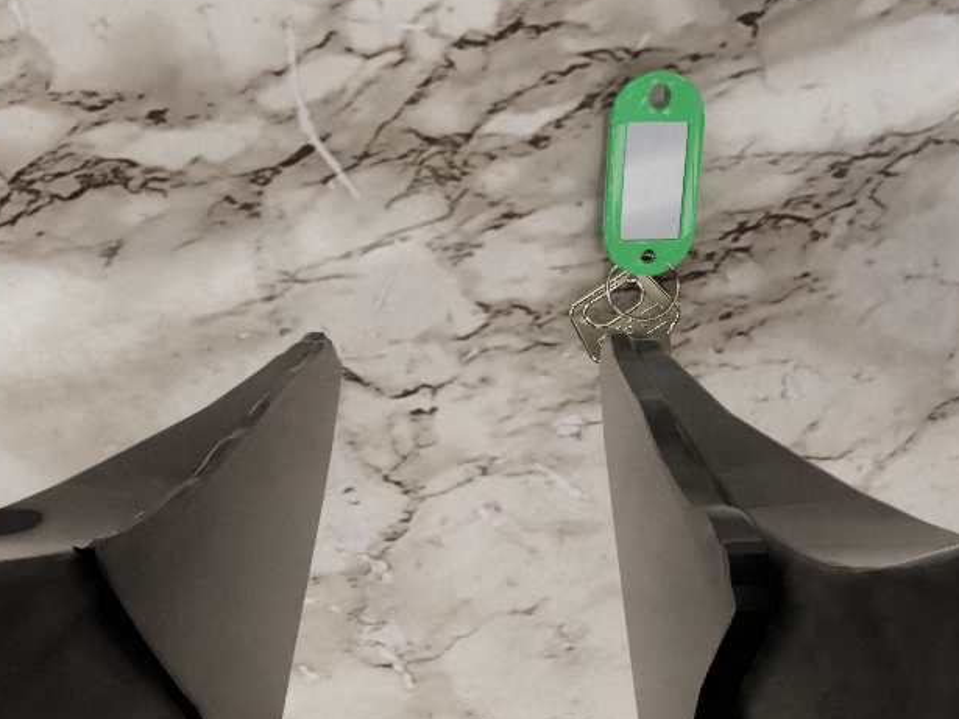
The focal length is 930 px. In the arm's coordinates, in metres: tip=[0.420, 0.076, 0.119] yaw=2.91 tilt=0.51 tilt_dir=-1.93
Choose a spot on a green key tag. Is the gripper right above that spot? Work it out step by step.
Green key tag: pixel (660, 162)
Spot straight below the gripper: (462, 166)
Gap right in the image ≈ 0.046 m
Gap up in the image ≈ 0.001 m
Image right, in the arm's axes = (cos(yaw), sin(yaw)) = (cos(2.91), sin(2.91)) = (-0.973, 0.230)
Image up, in the arm's axes = (-sin(yaw), cos(yaw)) = (-0.230, -0.973)
Move = gap right × image right + gap up × image up = 0.046 × (-0.973, 0.230) + 0.001 × (-0.230, -0.973) = (-0.045, 0.010) m
Goal = tip + move = (0.420, 0.076) + (-0.045, 0.010) = (0.375, 0.086) m
Length of the move = √((-0.045)² + 0.010²) = 0.046 m
Lined up (within 0.02 m)? 0.046 ≥ 0.02, so no
